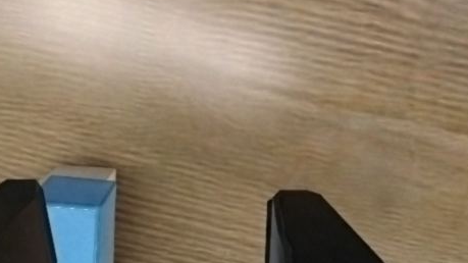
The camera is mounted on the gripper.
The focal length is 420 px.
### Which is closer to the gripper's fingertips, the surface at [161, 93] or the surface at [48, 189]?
the surface at [48, 189]

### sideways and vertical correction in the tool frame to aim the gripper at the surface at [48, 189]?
left by 5.7 cm; down by 3.2 cm

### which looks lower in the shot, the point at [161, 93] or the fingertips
the fingertips

